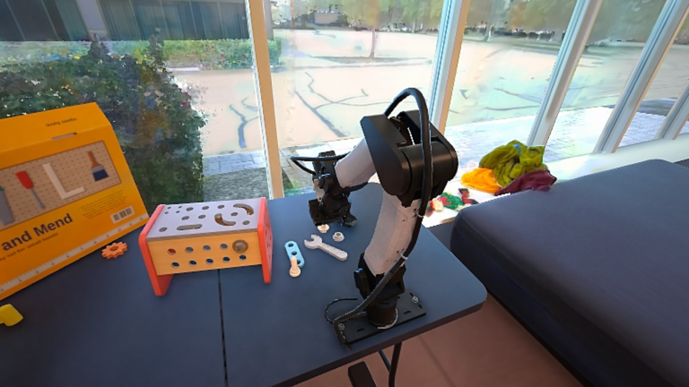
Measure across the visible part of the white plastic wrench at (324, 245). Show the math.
Actual size ≈ 10.9 cm
Opposite edges: (311, 241), (347, 254)
Apparent size = √((347 - 311)² + (254 - 241)²) = 38 px
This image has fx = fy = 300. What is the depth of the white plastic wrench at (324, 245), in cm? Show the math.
Depth = focal length · actual size / apparent size = 300 · 10.9 / 38 = 86.1 cm
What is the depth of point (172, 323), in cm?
60.6
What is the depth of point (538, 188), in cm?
164.9
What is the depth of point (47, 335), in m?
0.579
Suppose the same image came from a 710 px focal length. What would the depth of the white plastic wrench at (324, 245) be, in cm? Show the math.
Depth = focal length · actual size / apparent size = 710 · 10.9 / 38 = 203.7 cm
